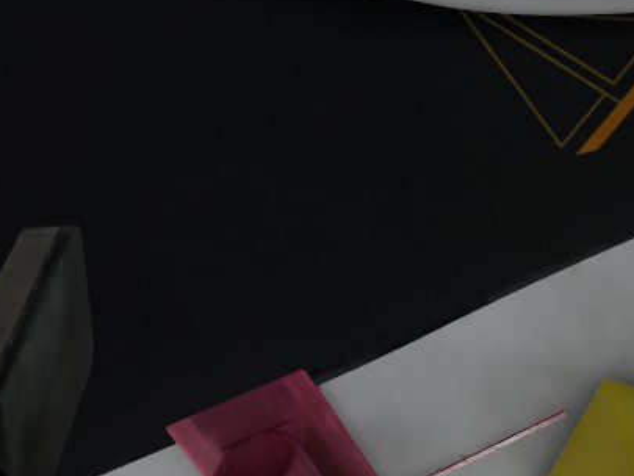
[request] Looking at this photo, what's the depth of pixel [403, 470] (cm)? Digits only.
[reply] 32.1
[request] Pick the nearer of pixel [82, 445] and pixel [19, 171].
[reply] pixel [19, 171]
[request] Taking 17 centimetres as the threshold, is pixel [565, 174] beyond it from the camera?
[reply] yes
